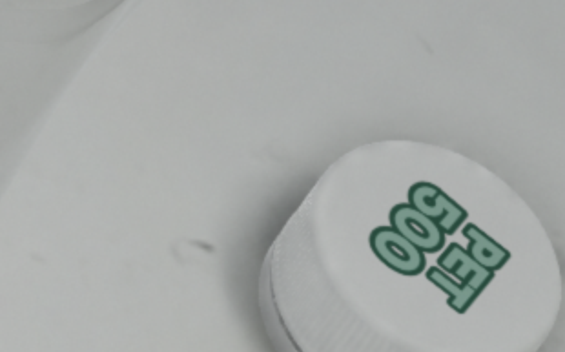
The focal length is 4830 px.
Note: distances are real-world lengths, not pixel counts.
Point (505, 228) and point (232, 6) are 4.6 cm apart.
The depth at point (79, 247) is 51.6 cm.
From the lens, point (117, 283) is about 51.5 cm away.
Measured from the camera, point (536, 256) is 52.2 cm away.
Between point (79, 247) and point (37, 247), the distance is 0.5 cm.
